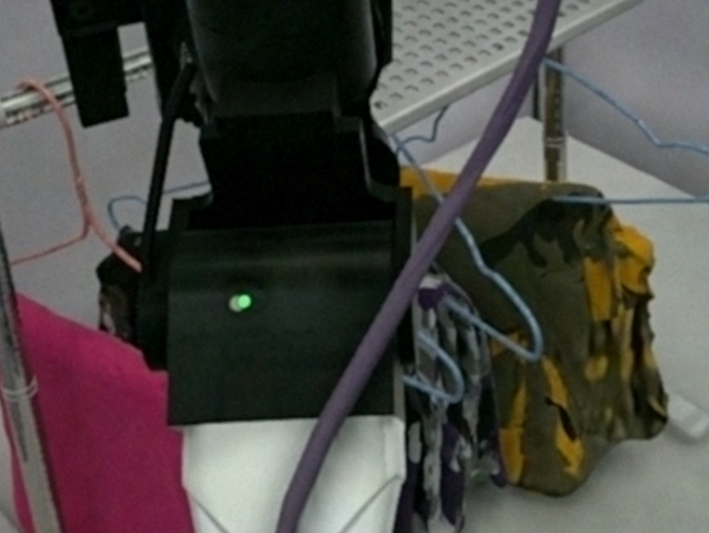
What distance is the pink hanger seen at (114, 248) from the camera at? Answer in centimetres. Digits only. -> 79.0
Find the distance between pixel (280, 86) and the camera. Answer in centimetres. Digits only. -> 37.6
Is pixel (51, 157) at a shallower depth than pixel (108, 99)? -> No
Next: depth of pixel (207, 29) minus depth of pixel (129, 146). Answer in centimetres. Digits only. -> -87.9
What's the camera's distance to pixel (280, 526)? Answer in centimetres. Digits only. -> 34.0
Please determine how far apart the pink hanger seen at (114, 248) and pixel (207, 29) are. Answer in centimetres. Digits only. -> 43.5
